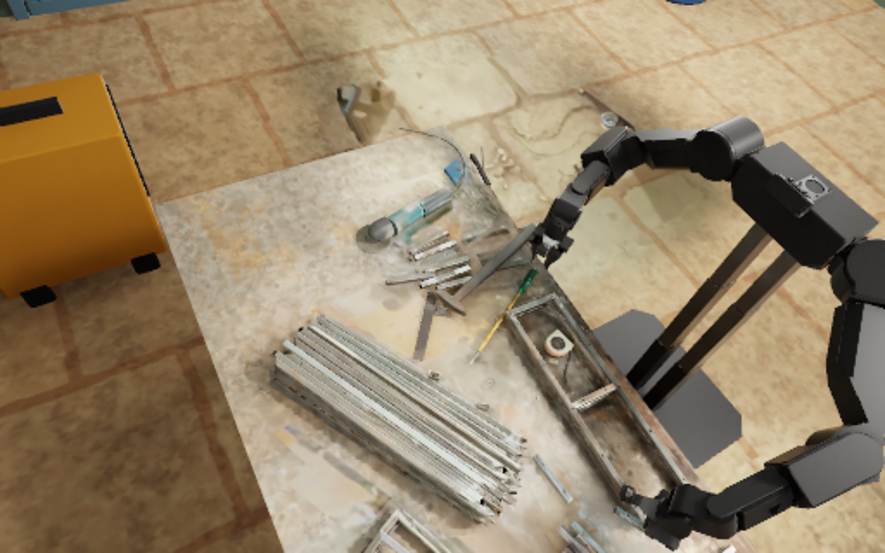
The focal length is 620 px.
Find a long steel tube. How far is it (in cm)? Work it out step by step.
Location: (436, 432)
Edges: (297, 334), (506, 480)
Apparent size = sqrt((506 - 297)**2 + (480 - 334)**2) = 255 px
Actual size ~ 58.9 cm
Depth = focal length * actual size / apparent size = 620 * 58.9 / 255 = 143.2 cm
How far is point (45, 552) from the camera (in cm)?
194.9
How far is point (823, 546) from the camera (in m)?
2.264
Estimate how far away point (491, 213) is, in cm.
188.7
